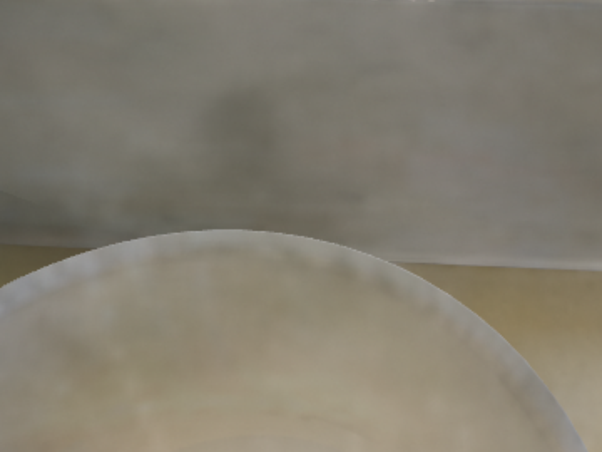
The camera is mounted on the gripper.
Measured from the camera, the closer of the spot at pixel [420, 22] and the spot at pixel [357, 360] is the spot at pixel [357, 360].
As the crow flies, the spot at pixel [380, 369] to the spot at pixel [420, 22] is 10.9 cm.
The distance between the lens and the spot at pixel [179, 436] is 13.5 cm.
